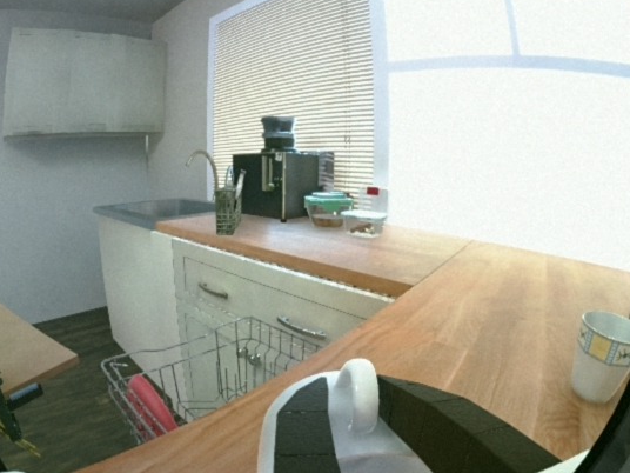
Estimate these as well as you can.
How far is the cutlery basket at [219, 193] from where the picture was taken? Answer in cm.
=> 100.4 cm.
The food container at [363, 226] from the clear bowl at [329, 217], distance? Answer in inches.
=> 5.3 in.
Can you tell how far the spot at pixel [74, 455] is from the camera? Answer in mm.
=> 912 mm.
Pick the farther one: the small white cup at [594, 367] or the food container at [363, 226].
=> The food container.
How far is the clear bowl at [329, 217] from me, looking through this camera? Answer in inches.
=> 43.4 in.
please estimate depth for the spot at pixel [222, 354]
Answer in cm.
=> 99.2 cm.
